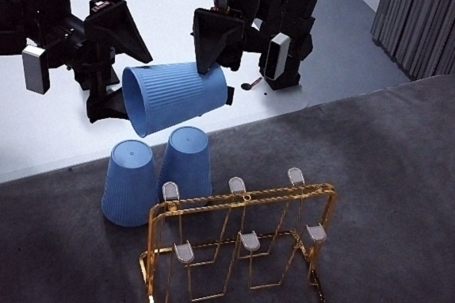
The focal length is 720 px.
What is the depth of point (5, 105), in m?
1.173
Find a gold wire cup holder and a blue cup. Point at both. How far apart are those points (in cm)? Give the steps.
Gold wire cup holder: pixel (251, 239), depth ≈ 85.4 cm
Blue cup: pixel (139, 177), depth ≈ 97.8 cm
Offset across the image ≈ 16.0 cm
Depth offset = 97.8 - 85.4 = 12.4 cm
Straight-line distance = sqrt(offset across the image^2 + depth offset^2) = sqrt(16.0^2 + 12.4^2) = 20.2 cm
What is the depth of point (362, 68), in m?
2.615
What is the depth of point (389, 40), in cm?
263.8
